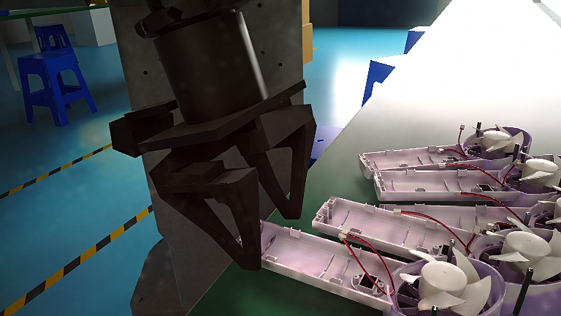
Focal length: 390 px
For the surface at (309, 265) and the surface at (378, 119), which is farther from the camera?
The surface at (378, 119).
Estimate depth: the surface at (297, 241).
About 30.4 cm.
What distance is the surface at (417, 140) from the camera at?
About 51.7 cm.
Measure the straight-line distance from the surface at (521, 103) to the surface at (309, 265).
About 53.0 cm.
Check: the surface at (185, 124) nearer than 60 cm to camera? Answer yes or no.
Yes.
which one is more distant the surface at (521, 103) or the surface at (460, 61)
The surface at (460, 61).
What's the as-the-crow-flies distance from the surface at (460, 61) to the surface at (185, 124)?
About 83.9 cm.
